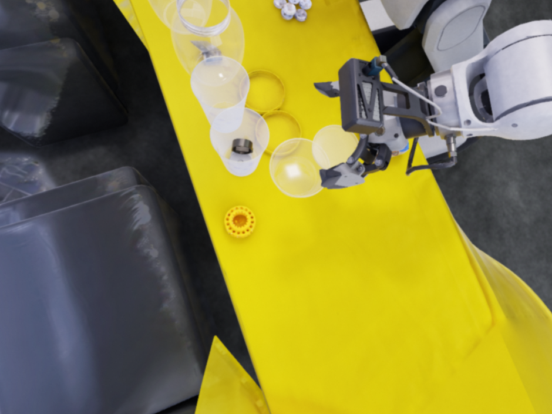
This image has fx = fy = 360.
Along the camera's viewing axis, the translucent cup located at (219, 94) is 66.5 centimeters out.
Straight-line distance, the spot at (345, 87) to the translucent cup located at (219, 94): 37.1 centimeters.
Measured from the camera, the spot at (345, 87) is 34.6 centimeters away.
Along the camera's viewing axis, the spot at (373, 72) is 33.9 centimeters out.
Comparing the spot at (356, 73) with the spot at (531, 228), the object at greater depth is the spot at (531, 228).
